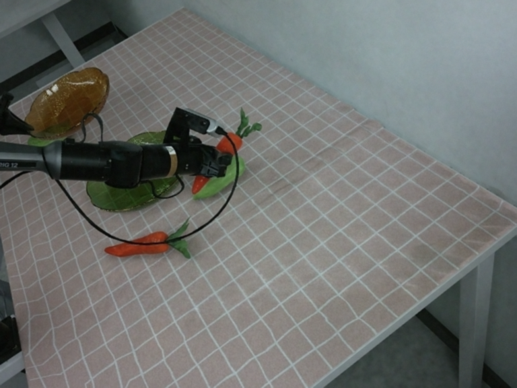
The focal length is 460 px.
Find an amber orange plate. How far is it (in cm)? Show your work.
Location: (53, 113)
Endpoints: (30, 134), (107, 75)
Apparent span = √((107 − 30)² + (134 − 75)²) = 97 px
Actual span ≈ 24.7 cm
Depth = focal length × actual span ÷ apparent span = 460 × 24.7 ÷ 97 = 117.1 cm
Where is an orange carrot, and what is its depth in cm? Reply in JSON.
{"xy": [237, 136], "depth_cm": 88.5}
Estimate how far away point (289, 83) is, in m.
1.13
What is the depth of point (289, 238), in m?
0.81
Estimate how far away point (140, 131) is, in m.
1.19
